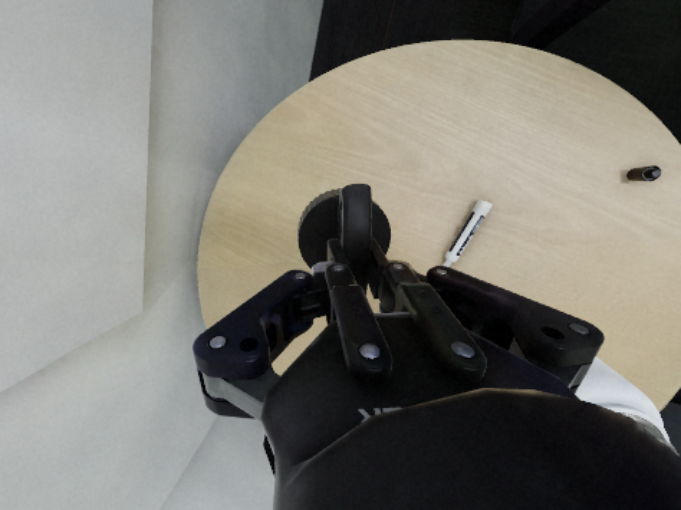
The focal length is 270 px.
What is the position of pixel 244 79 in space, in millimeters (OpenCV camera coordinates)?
(-209, -367, 534)

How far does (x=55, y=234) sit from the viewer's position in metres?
0.220

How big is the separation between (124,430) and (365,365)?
583 millimetres

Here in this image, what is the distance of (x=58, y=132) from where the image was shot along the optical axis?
0.663ft

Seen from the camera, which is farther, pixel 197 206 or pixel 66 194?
pixel 197 206

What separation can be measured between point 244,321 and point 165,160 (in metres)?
0.400

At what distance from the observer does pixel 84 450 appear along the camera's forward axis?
0.347 m

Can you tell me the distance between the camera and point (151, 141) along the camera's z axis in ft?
1.100

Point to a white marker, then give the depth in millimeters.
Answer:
(469, 229), 403 millimeters

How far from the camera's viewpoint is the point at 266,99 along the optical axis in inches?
26.10

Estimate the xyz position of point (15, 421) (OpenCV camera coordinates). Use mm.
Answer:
(-349, 176, 248)

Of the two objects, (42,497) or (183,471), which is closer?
(42,497)

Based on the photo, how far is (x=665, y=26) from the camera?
907 millimetres

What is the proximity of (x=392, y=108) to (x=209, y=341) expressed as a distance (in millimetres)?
400

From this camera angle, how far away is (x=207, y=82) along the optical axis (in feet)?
1.375

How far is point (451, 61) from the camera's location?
36.8cm

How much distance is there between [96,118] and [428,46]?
1.306 ft

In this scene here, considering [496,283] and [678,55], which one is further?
[678,55]
